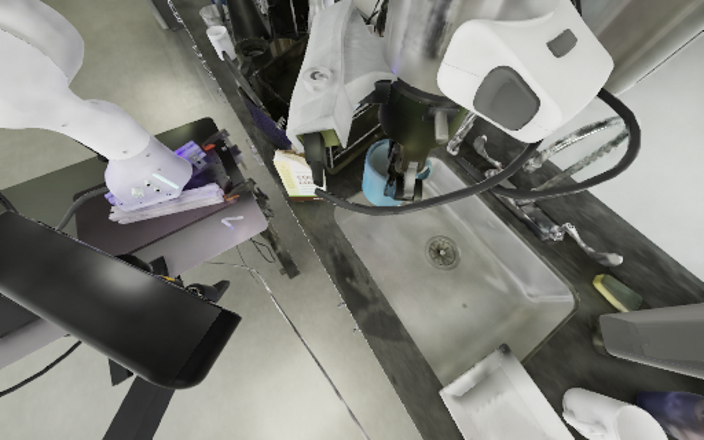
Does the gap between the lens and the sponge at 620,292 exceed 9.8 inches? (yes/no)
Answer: yes
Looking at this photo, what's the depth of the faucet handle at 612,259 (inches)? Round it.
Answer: about 17 inches
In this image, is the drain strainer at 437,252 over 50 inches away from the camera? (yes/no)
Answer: no
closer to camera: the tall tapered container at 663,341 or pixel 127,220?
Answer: the tall tapered container at 663,341
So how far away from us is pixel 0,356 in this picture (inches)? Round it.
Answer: about 20 inches
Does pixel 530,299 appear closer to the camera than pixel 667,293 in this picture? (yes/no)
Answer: no
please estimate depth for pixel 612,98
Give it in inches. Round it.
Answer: about 5 inches
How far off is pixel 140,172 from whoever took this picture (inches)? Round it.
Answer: about 21 inches
